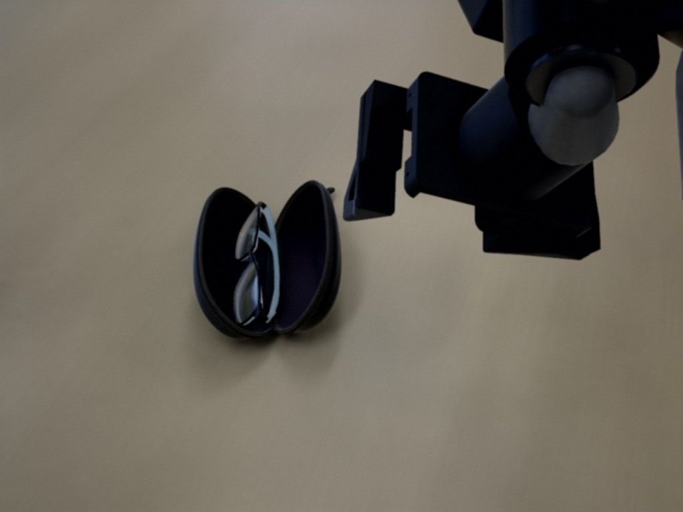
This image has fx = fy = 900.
[INFO] pixel (298, 445) or the folded glasses at (242, 295) nearer camera: pixel (298, 445)
[INFO] closer one (pixel (295, 63), pixel (591, 300)): pixel (591, 300)
[INFO] front-most of pixel (377, 310), pixel (673, 151): pixel (377, 310)
[INFO] pixel (261, 145) camera range: 911 mm
[INFO] range the folded glasses at (242, 295) to pixel (377, 310): 105 mm
